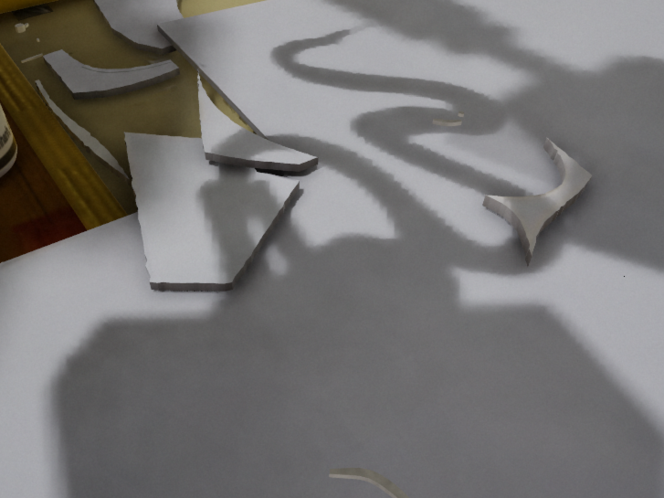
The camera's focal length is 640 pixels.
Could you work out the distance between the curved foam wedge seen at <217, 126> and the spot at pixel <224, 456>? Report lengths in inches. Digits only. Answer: 6.9
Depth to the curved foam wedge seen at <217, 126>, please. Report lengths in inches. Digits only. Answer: 12.7
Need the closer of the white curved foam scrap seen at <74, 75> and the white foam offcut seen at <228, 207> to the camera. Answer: white foam offcut
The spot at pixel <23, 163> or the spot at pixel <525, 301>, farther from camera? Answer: spot at pixel <23, 163>
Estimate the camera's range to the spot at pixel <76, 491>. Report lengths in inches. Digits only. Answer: 7.8
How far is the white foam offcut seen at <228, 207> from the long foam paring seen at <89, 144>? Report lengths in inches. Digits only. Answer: 3.8
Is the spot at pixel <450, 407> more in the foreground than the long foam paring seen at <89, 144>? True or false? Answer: True
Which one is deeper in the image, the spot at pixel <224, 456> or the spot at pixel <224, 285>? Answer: spot at pixel <224, 285>
